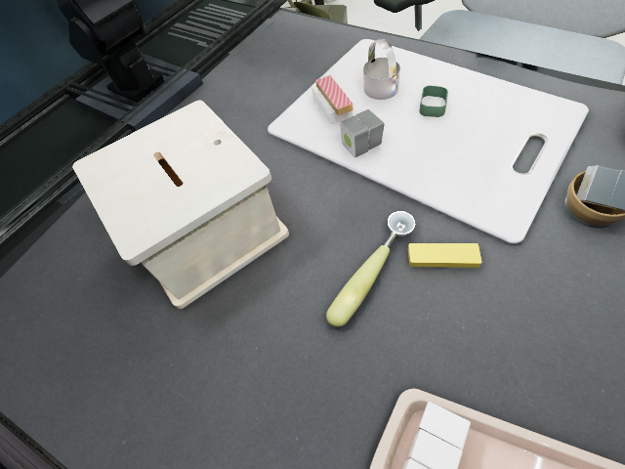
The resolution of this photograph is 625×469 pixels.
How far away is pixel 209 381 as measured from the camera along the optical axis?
0.37 m

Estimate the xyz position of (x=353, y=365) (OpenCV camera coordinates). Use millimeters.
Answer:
(39, 125, 360)

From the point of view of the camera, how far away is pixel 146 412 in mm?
363

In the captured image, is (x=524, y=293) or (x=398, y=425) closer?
(x=398, y=425)

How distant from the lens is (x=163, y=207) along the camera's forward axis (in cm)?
35.3

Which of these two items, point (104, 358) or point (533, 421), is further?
point (104, 358)

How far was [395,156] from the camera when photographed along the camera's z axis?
49.3cm

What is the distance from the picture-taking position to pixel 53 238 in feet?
1.63

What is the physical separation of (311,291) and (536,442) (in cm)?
23.9

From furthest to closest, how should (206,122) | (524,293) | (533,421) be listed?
(206,122), (524,293), (533,421)

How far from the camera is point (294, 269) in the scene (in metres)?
0.43

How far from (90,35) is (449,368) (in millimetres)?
583

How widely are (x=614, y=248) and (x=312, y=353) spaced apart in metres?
0.34

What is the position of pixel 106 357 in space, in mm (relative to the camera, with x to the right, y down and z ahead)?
(-207, 124, 399)

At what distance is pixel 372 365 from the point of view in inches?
14.07

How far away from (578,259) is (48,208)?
0.65 meters

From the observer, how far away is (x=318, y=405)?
0.34m
